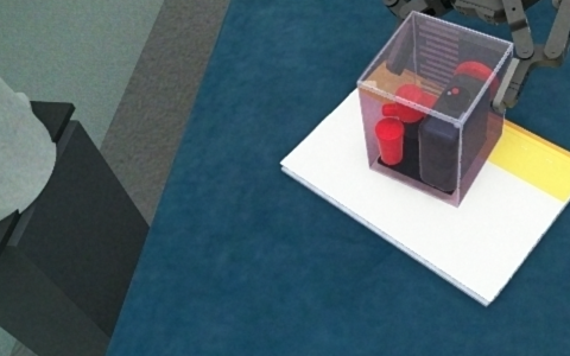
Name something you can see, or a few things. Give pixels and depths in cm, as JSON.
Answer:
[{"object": "clear box", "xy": [436, 140], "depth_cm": 46.0}]

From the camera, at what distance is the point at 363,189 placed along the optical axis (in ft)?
1.811

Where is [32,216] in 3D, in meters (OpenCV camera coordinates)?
(-0.221, 0.034, 0.615)

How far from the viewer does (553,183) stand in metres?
0.520

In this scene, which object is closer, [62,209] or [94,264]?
[62,209]

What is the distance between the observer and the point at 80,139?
2.220ft

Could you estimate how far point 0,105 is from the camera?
0.590 m

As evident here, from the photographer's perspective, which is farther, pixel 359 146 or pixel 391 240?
pixel 359 146

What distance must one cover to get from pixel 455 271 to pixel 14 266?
398 mm

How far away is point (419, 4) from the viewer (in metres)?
0.502

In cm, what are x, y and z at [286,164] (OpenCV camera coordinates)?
(0.2, -1.2, 58.1)

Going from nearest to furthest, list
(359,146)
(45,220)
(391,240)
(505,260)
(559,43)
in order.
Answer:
(559,43) < (505,260) < (391,240) < (359,146) < (45,220)

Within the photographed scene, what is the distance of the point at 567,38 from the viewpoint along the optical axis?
1.481ft

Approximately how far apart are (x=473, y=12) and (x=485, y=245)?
17.6 centimetres

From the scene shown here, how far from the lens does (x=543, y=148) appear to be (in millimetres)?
539

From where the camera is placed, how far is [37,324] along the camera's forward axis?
0.769m

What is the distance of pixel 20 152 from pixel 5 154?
0.054 ft

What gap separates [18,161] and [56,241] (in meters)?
0.090
